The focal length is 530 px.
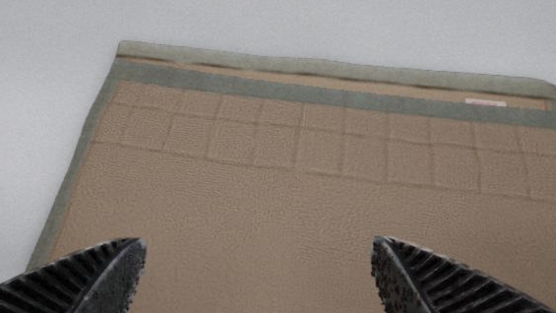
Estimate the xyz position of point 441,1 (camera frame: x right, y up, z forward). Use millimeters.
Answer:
(136, 129, 446)

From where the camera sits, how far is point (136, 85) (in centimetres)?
38.3

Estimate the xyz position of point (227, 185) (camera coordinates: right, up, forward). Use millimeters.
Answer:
(-32, -18, 337)

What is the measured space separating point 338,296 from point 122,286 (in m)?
0.18

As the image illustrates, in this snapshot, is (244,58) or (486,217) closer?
(486,217)

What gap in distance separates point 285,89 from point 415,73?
97 mm

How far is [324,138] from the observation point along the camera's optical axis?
356 millimetres

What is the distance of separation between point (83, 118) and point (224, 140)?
107 mm

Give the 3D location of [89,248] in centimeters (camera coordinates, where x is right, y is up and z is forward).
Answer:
(-4.7, -2.3, 13.0)

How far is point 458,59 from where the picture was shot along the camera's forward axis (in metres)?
0.41

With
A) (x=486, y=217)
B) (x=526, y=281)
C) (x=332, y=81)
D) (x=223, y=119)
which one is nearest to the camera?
(x=526, y=281)

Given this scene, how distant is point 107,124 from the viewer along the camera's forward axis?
360 millimetres

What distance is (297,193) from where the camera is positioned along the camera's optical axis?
33.3 centimetres

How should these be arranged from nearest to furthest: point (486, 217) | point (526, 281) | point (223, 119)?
point (526, 281), point (486, 217), point (223, 119)

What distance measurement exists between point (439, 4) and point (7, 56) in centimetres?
35.0

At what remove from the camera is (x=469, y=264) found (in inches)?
12.15

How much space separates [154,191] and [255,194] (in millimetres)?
64

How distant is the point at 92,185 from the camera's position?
1.088 feet

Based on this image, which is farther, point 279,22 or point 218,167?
point 279,22

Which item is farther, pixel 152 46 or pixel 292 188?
pixel 152 46

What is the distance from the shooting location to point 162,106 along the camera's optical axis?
372mm

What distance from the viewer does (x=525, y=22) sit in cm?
43.3

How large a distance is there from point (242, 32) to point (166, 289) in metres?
0.22
